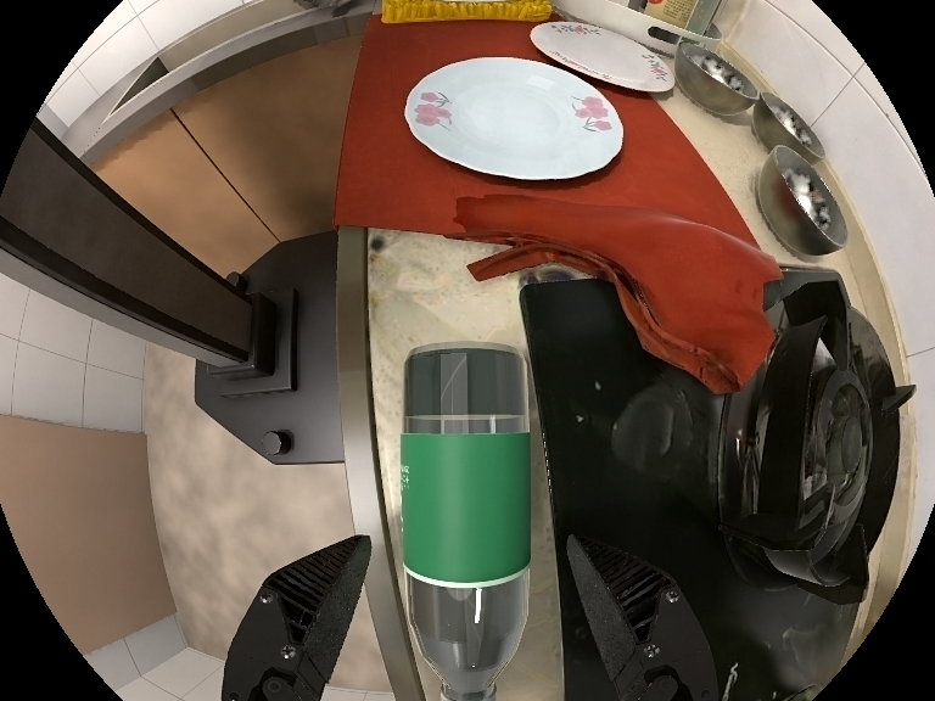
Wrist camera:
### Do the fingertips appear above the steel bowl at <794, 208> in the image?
No

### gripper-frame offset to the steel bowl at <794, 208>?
Right: 265 mm, then up: 192 mm, then forward: 55 mm

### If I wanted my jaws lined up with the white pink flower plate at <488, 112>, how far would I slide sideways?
Right: 16 mm

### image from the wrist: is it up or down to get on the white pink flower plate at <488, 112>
Up

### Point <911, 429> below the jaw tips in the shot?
No

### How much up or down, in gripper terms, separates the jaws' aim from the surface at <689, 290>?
Up: 113 mm

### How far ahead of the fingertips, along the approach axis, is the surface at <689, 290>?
38 mm

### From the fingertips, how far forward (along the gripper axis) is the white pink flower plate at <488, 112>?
127 mm

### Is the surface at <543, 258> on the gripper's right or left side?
Right

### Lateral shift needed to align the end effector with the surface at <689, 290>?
Right: 127 mm

